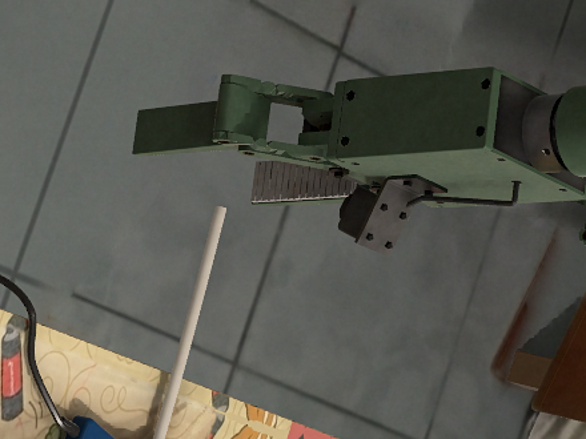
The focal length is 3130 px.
[INFO] the surface at (368, 133) z distance from camera: 1.49 m
[INFO] sensor-to-surface at (561, 184) distance: 1.50 m
[INFO] deeper object, the surface at (562, 373) vs the surface at (510, 156): The surface at (562, 373)
